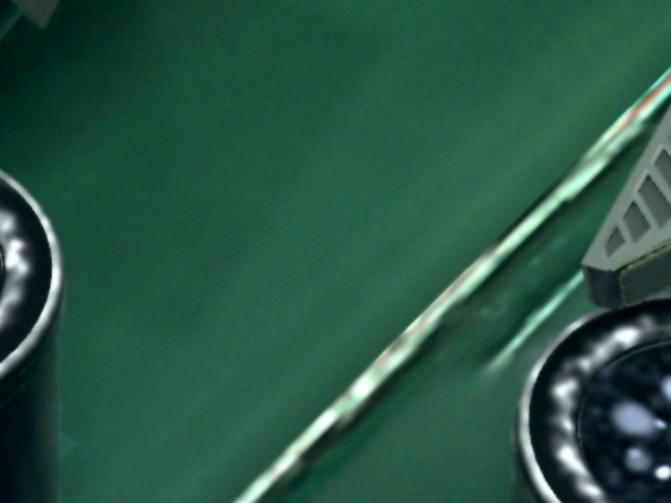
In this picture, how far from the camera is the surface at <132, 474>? 60.3 cm
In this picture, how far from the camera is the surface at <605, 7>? 70.3 cm
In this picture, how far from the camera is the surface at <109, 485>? 60.1 cm
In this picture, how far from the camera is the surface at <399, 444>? 61.2 cm
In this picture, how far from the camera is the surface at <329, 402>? 61.8 cm
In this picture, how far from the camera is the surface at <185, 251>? 64.4 cm
